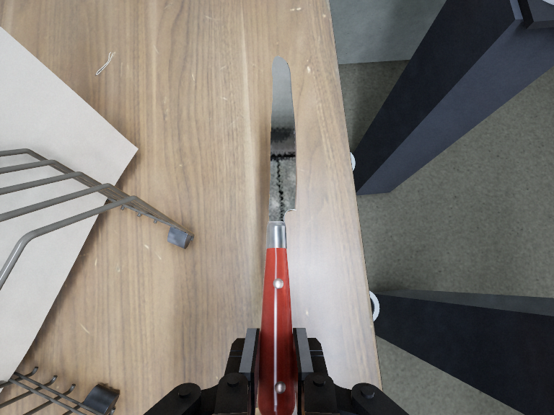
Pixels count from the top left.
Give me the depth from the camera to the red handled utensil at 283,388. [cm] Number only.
16.3
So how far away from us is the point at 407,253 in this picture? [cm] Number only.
121.2
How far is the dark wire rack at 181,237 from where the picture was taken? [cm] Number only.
32.8
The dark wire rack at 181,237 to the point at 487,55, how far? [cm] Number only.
49.3
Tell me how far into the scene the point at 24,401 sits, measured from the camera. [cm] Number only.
31.1
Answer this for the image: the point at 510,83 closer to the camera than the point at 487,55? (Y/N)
N
